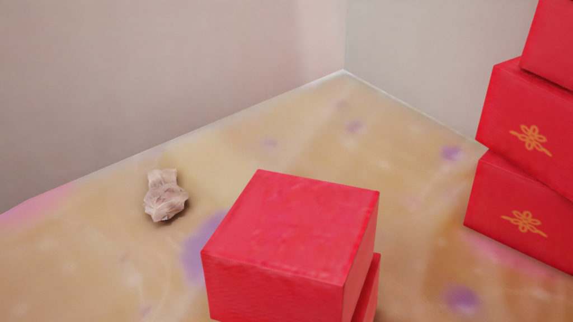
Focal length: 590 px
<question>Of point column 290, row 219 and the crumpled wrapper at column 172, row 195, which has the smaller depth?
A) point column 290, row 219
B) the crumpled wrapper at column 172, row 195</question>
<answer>A)</answer>
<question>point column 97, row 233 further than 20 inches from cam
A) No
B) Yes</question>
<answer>A)</answer>
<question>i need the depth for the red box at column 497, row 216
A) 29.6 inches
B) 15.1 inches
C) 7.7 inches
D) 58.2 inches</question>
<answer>B)</answer>
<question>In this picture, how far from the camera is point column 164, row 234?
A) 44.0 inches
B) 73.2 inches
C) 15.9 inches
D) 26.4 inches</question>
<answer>C)</answer>
